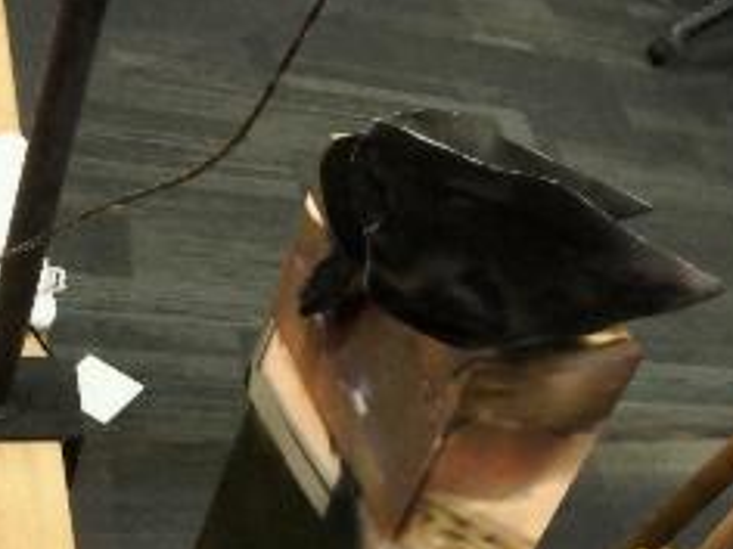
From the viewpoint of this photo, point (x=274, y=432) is 1.77 m away.
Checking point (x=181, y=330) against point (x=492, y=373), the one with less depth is point (x=492, y=373).
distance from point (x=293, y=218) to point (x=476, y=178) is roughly 1.32 m
